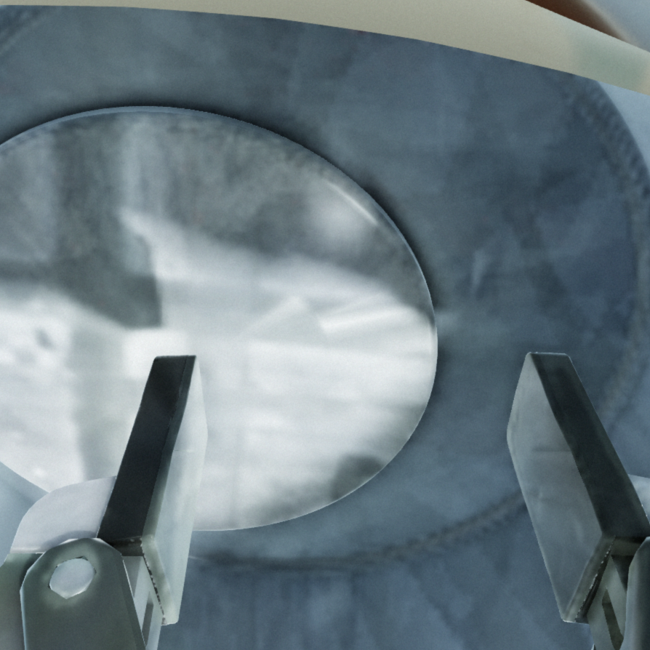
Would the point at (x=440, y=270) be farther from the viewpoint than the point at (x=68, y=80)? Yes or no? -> Yes
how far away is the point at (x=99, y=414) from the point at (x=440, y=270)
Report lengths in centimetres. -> 8.2 cm
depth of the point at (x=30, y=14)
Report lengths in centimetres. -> 10.9 cm
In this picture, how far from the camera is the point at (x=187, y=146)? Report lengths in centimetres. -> 11.6 cm
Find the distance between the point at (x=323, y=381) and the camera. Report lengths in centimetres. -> 14.6 cm
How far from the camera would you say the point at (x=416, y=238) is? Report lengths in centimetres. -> 13.3 cm
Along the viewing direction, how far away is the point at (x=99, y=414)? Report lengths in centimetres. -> 15.2 cm
